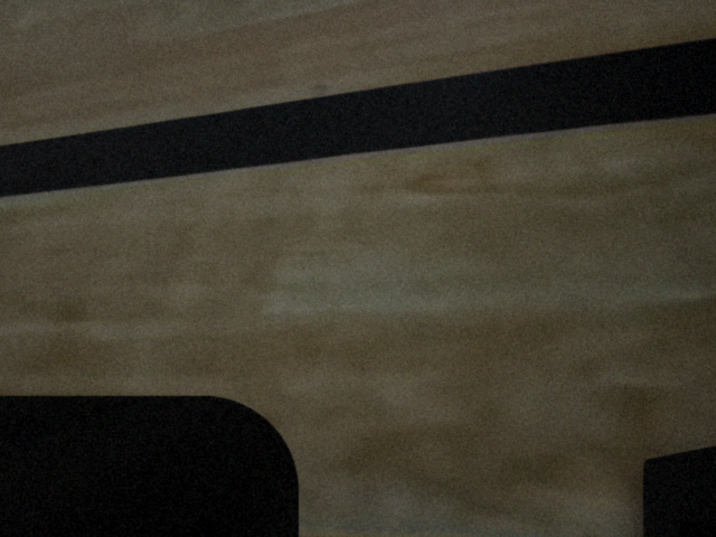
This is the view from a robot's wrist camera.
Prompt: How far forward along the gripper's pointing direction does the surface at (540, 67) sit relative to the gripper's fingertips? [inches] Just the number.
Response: 4.6

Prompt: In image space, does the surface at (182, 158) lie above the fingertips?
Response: yep

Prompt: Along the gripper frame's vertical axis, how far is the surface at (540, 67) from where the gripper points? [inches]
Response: 4.4 up

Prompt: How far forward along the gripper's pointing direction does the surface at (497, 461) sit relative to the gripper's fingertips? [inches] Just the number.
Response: 1.0

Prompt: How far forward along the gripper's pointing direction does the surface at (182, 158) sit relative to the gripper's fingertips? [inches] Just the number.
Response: 5.7

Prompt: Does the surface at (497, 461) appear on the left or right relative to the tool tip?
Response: right

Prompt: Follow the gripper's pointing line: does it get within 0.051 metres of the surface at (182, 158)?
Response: nope

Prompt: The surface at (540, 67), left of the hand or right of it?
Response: right

